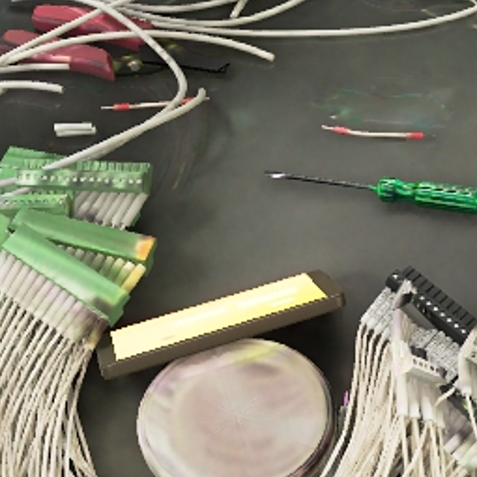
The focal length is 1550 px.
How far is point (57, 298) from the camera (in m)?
0.89
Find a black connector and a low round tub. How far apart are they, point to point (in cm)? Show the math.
Black connector: at (457, 328), depth ≈ 83.6 cm
Low round tub: at (236, 423), depth ≈ 81.9 cm
Gap in the image plane ≈ 12.7 cm
Depth gap = 83.6 − 81.9 = 1.7 cm
Distance = √(gap in the image plane² + depth gap²) = √(12.7² + 1.7²) = 12.8 cm
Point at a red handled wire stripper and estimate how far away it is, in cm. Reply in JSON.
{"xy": [148, 62], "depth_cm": 108.6}
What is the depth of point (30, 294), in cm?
89.2
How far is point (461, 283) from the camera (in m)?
0.93
